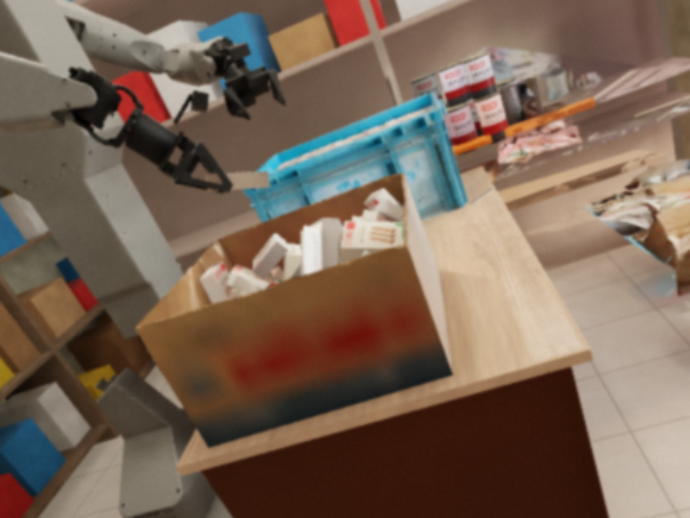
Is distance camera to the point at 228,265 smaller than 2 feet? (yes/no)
No.
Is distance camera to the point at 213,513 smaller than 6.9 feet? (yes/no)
Yes.
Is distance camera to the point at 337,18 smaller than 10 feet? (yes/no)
Yes.
